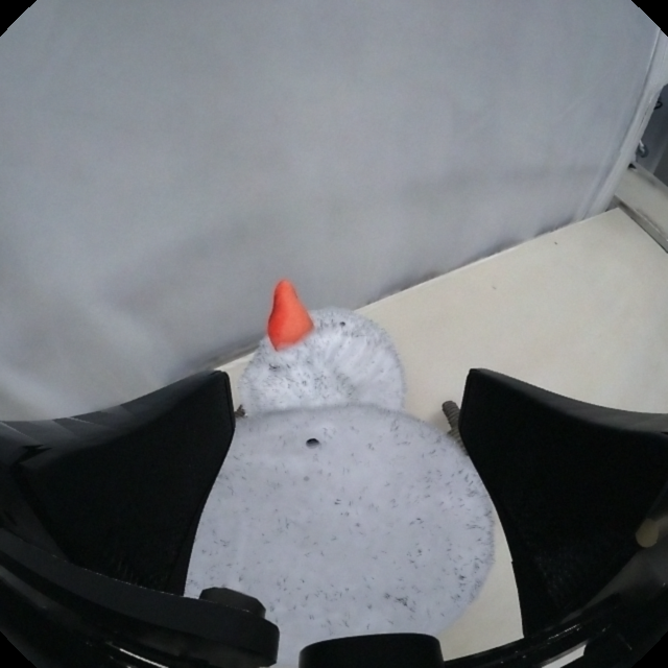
(1) What's the depth to the spot at pixel 245,360? Measure in cm.
Solution: 25.4 cm
(2) Depth-wise, which is further back, the spot at pixel 607,475 or the spot at pixel 594,283?
Solution: The spot at pixel 594,283
(3) what depth is the spot at pixel 604,318 at
Measure in cm.
Solution: 28.4 cm
